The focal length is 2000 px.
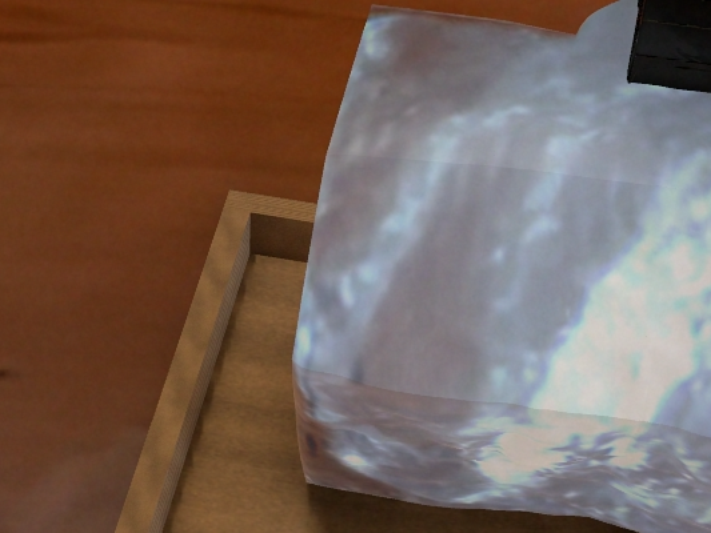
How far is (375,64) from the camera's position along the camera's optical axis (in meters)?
0.456

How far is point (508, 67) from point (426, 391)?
0.076 meters

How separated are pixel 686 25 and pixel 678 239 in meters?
0.047

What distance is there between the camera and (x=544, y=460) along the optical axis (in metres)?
0.473

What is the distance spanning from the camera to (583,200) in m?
0.431

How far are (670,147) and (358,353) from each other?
0.268 feet

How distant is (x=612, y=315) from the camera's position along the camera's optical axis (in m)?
0.436

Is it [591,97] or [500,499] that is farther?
[500,499]

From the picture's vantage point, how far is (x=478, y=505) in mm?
523

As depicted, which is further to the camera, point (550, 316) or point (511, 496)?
point (511, 496)

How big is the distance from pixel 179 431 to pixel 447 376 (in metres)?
0.109

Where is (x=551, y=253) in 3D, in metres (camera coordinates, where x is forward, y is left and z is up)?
(0.433, -0.042, 0.003)

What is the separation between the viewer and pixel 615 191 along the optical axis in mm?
430

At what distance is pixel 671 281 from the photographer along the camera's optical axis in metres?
0.432

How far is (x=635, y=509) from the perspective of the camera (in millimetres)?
507

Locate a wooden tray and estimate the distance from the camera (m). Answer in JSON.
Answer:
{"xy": [188, 388], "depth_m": 0.535}

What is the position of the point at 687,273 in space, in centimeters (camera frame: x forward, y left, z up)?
(43.2, -7.1, -0.2)

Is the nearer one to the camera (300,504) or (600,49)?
(600,49)
